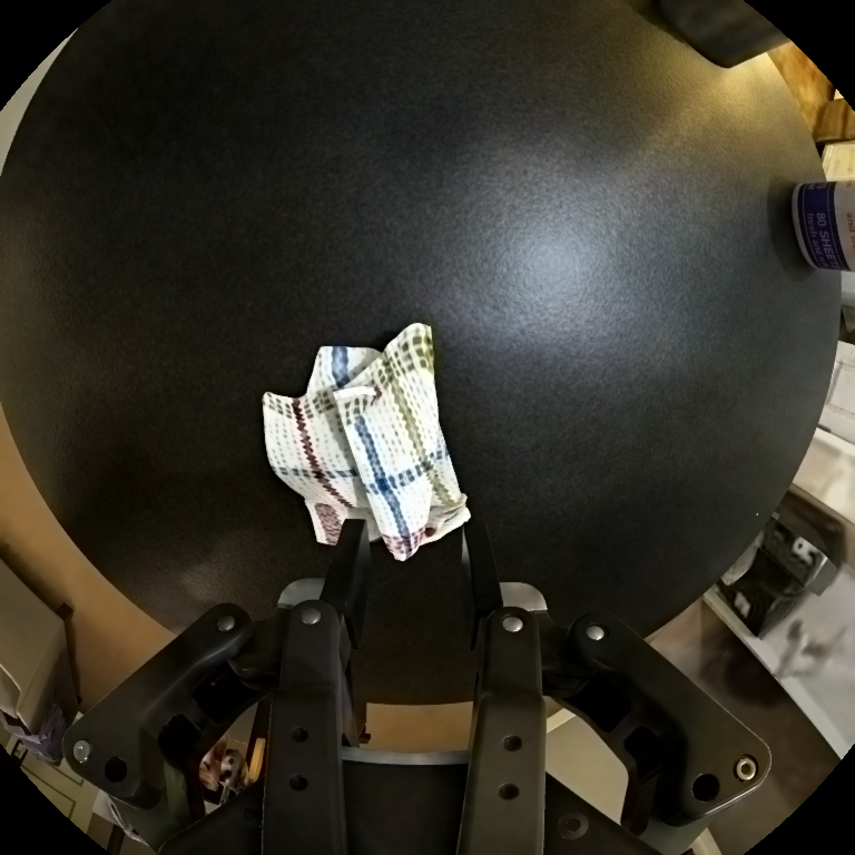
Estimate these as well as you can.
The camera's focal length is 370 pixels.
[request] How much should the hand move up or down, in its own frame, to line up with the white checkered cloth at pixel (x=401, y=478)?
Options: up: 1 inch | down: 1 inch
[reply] down: 1 inch
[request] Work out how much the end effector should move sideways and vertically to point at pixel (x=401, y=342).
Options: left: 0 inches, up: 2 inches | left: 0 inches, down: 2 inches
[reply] left: 0 inches, up: 2 inches
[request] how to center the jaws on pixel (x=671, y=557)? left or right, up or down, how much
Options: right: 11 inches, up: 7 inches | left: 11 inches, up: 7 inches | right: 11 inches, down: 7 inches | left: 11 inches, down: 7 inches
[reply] right: 11 inches, down: 7 inches
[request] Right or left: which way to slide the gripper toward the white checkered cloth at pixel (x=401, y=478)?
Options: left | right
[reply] left
